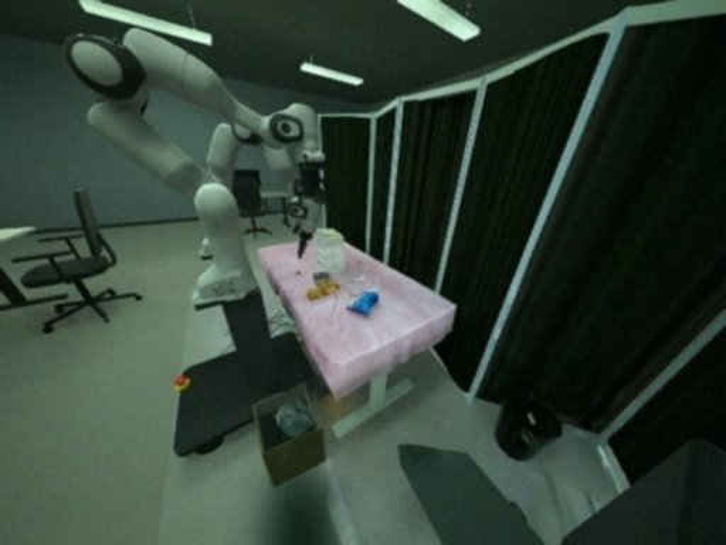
Is the spot at pixel column 487, row 331 farther from the camera than the blue snack bag at column 360, row 305, or is it the other way around?
=> the spot at pixel column 487, row 331
Please report the distance between the lens and the spot at pixel column 678, row 291. (in inches)
=> 31.2in
What's the range from the camera to the spot at pixel column 346, row 324 in inches?
=> 37.3in
